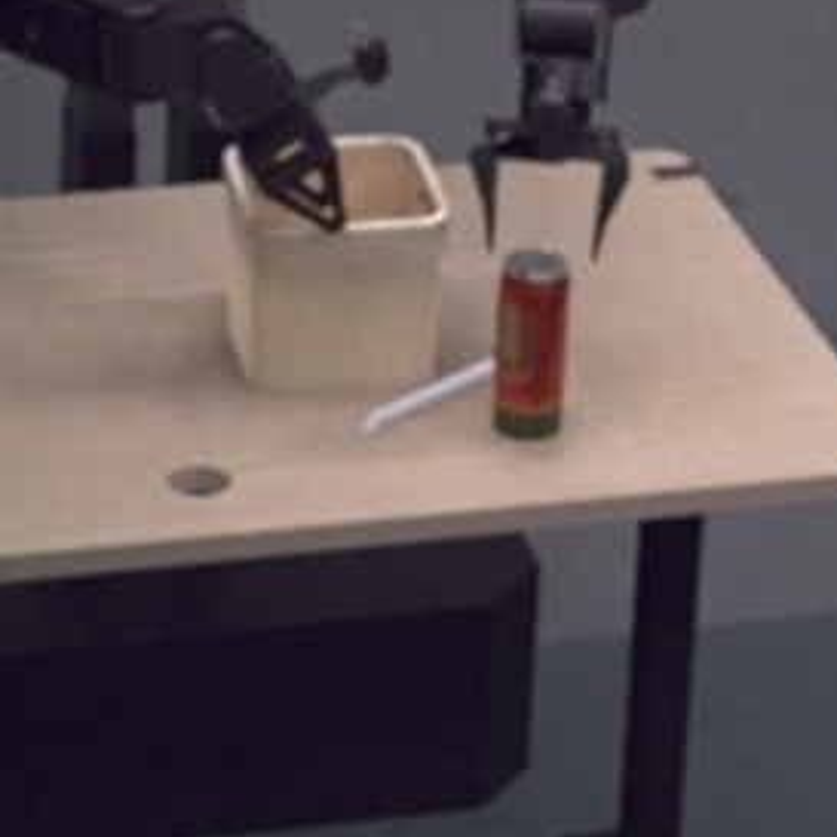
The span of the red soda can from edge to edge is 0.06 metres.
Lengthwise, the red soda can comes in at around 0.15 metres.
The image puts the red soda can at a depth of 4.48 metres.
